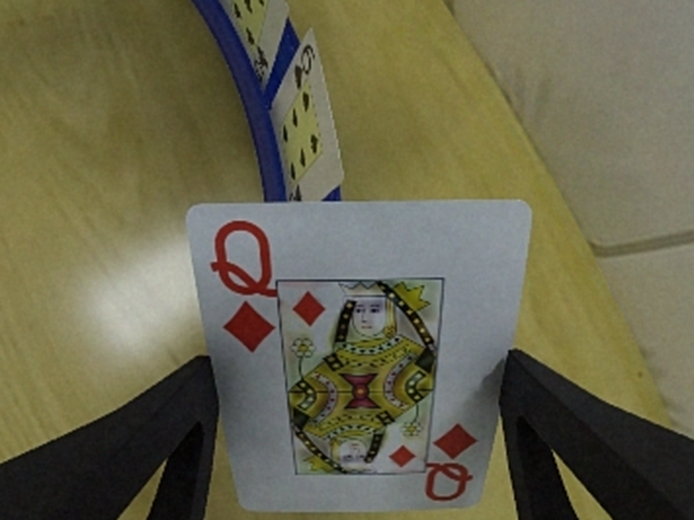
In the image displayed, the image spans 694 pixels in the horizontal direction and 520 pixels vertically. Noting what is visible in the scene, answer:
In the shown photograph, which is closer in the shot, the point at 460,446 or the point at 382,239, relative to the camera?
the point at 382,239

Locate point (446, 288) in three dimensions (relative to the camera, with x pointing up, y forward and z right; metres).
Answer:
(-0.006, 0.106, 0.019)

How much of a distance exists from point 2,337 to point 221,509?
134 millimetres

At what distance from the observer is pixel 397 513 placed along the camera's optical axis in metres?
0.28

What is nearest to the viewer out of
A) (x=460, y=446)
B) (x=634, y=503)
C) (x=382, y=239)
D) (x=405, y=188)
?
(x=634, y=503)

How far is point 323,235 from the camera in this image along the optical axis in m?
0.10

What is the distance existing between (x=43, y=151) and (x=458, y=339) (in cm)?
23.3

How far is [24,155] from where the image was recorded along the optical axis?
247 mm

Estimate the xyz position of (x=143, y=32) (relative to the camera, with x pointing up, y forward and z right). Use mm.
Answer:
(121, 273, -110)

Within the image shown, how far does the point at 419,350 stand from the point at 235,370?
38 millimetres

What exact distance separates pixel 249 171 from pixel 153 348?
0.10m

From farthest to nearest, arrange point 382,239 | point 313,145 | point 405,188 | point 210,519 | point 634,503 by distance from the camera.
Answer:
point 405,188, point 210,519, point 313,145, point 382,239, point 634,503

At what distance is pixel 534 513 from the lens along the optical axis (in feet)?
0.31

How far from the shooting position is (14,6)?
0.25 metres

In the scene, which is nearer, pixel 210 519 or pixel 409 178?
pixel 210 519

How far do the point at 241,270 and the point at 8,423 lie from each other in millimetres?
204

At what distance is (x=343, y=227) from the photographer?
100mm

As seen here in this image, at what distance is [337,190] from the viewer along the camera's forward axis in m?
0.25

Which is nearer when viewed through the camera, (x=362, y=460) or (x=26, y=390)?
(x=362, y=460)

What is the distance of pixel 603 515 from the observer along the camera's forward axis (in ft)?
1.03

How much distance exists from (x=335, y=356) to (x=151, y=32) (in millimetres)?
238

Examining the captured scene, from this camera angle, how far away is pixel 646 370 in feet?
1.11

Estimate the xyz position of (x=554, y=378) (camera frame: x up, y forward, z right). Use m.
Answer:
(-0.021, 0.094, 0.036)
